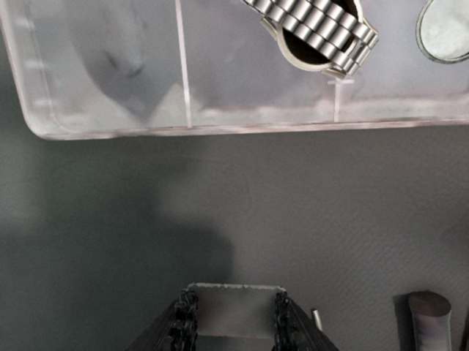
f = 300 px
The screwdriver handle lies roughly 9 centimeters from the fingertips.
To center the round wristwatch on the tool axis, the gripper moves 3 centimeters right and 8 centimeters up.
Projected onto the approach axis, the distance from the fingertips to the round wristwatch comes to 3 centimeters.
